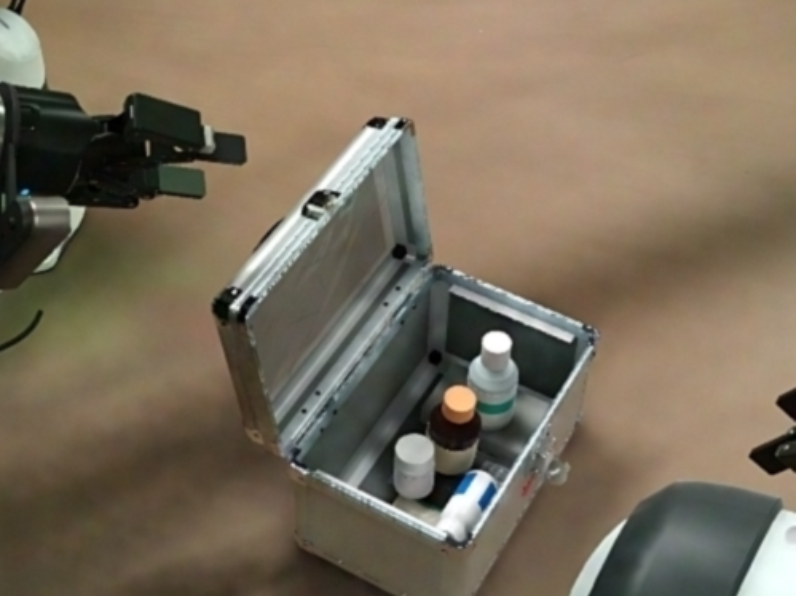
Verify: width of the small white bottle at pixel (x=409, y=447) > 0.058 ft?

yes

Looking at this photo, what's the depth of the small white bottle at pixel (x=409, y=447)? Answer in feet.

4

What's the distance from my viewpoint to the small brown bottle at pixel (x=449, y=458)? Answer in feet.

4

